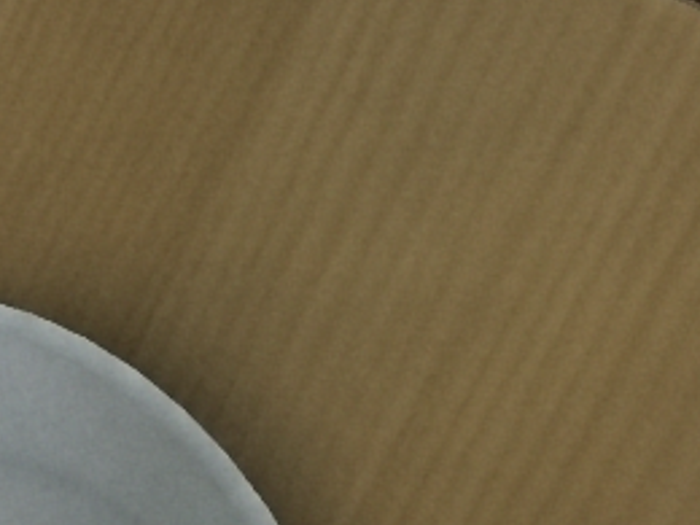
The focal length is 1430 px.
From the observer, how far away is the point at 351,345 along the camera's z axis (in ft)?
0.546

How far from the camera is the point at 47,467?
0.178 m

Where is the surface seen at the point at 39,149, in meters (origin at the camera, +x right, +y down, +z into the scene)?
(-0.041, -0.015, 0.190)

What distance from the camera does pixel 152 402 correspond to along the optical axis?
15.5 centimetres

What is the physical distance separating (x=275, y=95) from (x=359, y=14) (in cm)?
1.4

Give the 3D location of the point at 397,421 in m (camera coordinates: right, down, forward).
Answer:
(0.005, 0.018, 0.163)

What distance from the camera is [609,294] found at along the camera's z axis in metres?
0.153

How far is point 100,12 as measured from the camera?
18.8 cm

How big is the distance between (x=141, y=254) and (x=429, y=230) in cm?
4.0

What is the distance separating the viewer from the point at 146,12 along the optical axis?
18.5 cm

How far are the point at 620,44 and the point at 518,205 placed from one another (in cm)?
2.1

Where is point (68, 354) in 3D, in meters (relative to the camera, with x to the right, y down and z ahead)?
(-0.032, 0.010, 0.161)

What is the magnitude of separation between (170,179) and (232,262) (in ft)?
0.047

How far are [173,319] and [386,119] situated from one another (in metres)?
0.037

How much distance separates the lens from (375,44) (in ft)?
0.556

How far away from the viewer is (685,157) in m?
0.151

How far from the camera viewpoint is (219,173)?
0.581 ft
